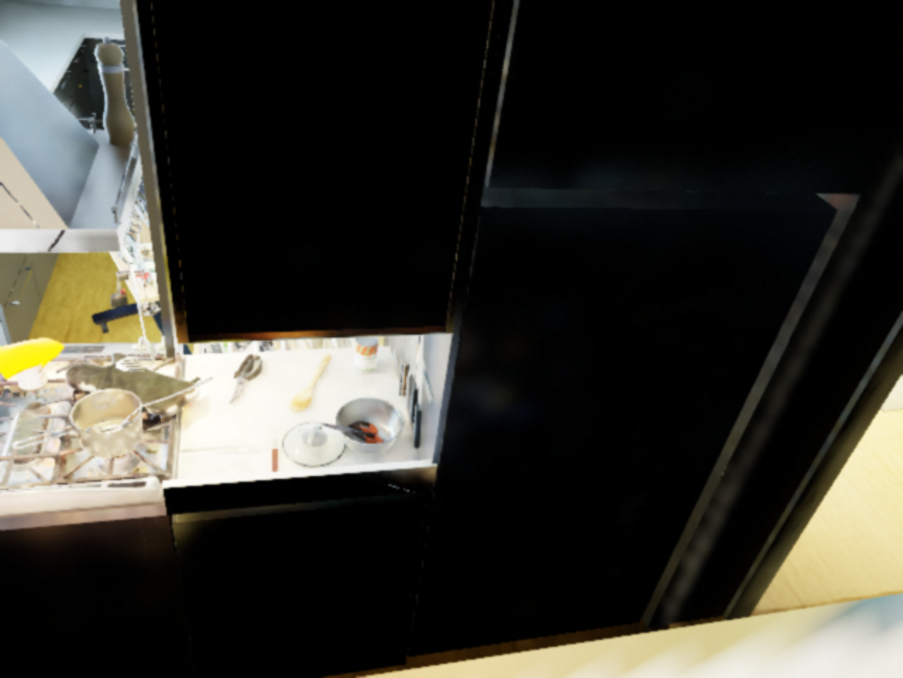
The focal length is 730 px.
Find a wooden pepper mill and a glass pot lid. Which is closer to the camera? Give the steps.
Wooden pepper mill: pixel (114, 108), depth: about 160.6 cm
Glass pot lid: pixel (311, 442), depth: about 203.5 cm
Depths: 160.6 < 203.5
Closer: wooden pepper mill
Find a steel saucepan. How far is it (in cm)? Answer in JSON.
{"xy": [110, 403], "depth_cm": 197.9}
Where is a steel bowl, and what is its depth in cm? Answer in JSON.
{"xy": [387, 423], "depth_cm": 217.9}
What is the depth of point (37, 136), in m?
1.35
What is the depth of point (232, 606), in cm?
212.6
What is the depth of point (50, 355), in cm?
202.2
